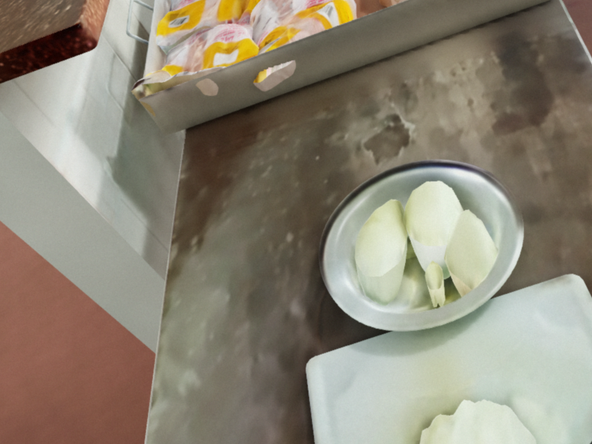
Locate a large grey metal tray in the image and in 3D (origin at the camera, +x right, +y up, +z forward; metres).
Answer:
(378, 39), at (0.117, 0.258, 0.930)

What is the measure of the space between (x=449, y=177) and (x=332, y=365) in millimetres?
246

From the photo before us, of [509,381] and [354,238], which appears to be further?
[354,238]

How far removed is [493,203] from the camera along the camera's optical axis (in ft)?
2.25

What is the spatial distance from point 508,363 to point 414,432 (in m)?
0.11

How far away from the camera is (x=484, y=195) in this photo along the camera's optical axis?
70.0cm

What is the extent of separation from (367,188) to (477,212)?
127 mm

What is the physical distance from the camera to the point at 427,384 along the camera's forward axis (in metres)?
0.62

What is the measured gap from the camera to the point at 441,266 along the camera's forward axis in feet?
2.23

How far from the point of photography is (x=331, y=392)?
65.1 centimetres

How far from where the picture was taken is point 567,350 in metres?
0.59

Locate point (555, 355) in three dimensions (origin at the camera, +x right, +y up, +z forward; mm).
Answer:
(235, -121, 588)

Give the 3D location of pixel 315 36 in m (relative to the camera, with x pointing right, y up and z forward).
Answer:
(0.027, 0.259, 0.919)

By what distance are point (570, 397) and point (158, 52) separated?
83.5cm

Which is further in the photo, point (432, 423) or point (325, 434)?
point (325, 434)

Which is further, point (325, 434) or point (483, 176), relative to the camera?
point (483, 176)

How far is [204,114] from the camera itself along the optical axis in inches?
39.91

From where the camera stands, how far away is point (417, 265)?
0.71m
